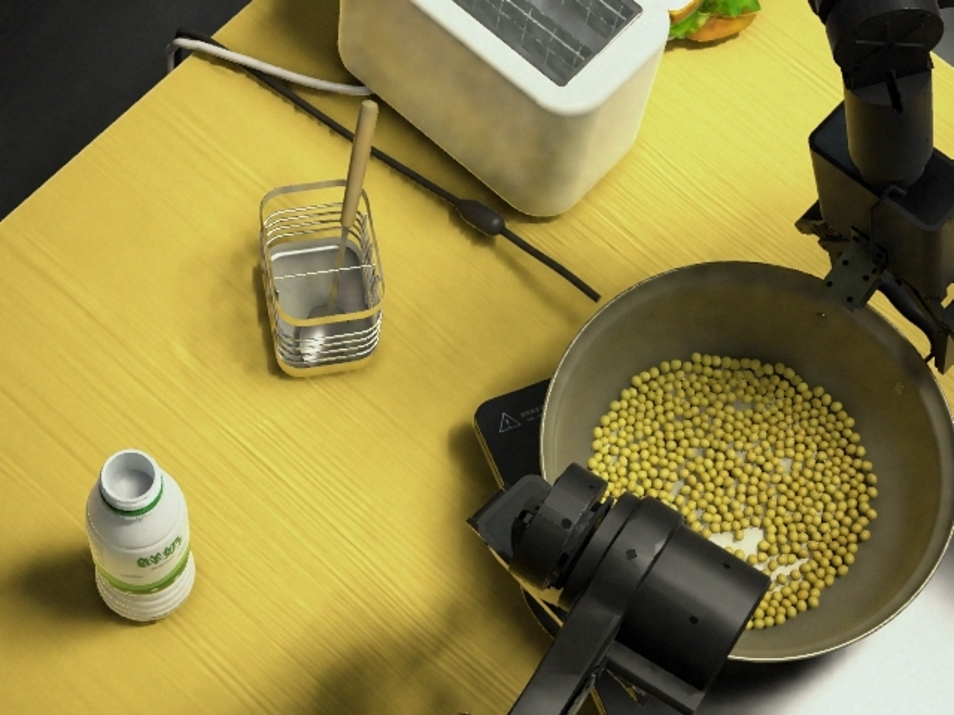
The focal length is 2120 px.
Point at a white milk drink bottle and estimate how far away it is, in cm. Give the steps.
Position in the image: (117, 513)
Edges: (89, 541), (188, 528)
Size in the image = √((188 − 89)² + (541 − 528)²) = 100 px
Real size ≈ 6.0 cm
Depth = focal length × real size / size in the image = 2120 × 6.0 / 100 = 127.2 cm
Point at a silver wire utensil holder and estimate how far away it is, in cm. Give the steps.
Position in the image: (297, 268)
Edges: (307, 183), (339, 372)
Size in the image = √((339 − 307)² + (372 − 183)²) = 192 px
Real size ≈ 13.3 cm
Depth = focal length × real size / size in the image = 2120 × 13.3 / 192 = 146.9 cm
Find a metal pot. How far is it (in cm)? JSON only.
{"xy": [862, 376], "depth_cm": 140.9}
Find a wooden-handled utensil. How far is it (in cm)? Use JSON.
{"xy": [351, 204], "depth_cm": 141.6}
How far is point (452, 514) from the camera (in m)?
1.434
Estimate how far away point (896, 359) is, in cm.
137.7
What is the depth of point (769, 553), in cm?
138.2
